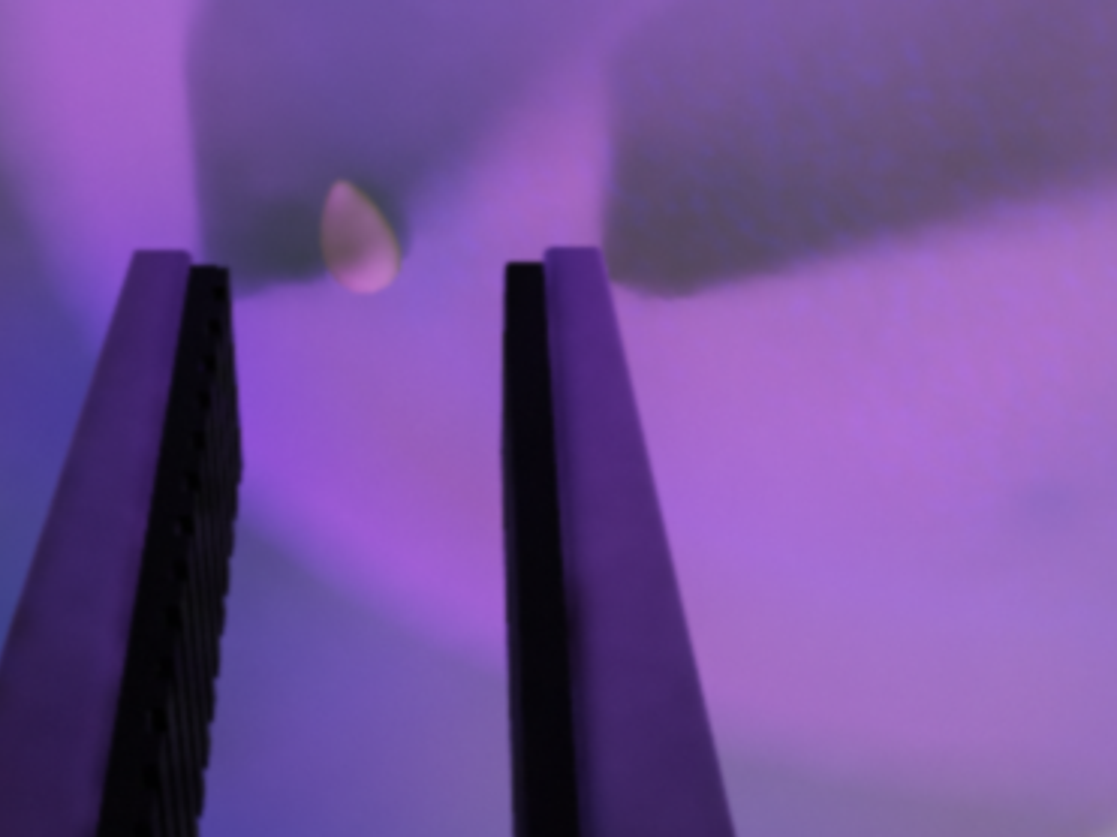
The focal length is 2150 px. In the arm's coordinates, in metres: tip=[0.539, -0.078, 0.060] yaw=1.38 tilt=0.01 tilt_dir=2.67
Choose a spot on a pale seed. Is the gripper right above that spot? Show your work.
Pale seed: at (359, 266)
Where the gripper would land: (374, 253)
Gap right in the picture ≈ -0.002 m
Gap up in the picture ≈ -0.001 m
Picture right, in the arm's axes = (cos(yaw), sin(yaw)) = (cos(1.38), sin(1.38)) = (0.190, 0.982)
Picture up, in the arm's axes = (-sin(yaw), cos(yaw)) = (-0.982, 0.190)
Move = gap right × picture right + gap up × picture up = -0.002 × (0.190, 0.982) + (-0.001) × (-0.982, 0.190) = (0.001, -0.002) m
Goal = tip + move = (0.539, -0.078) + (0.001, -0.002) = (0.540, -0.080) m
Distance to move = √(0.001² + (-0.002)²) = 0.002 m
Lined up (within 0.02 m)? 0.002 < 0.02, so yes
